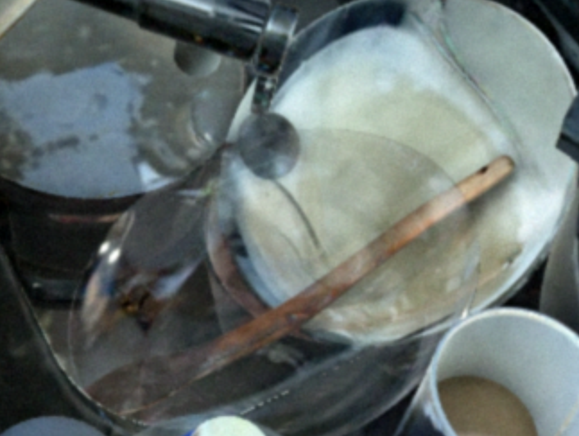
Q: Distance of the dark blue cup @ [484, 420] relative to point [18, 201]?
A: 30.7cm
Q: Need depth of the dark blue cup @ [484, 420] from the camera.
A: 54.2cm
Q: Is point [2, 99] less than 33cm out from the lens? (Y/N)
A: N
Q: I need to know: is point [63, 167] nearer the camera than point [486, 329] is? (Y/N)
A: N
